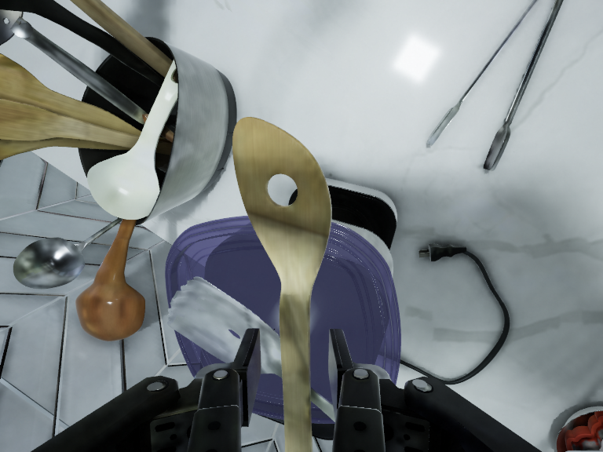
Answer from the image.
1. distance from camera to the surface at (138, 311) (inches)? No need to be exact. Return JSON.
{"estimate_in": 15}
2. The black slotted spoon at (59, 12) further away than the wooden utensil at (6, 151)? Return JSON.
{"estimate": false}
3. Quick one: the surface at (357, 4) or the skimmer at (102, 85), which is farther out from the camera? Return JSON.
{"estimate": "surface at (357, 4)"}
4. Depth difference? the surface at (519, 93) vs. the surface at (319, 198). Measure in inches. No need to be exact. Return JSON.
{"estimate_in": 7}
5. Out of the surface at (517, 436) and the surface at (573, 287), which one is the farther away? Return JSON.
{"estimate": "surface at (573, 287)"}
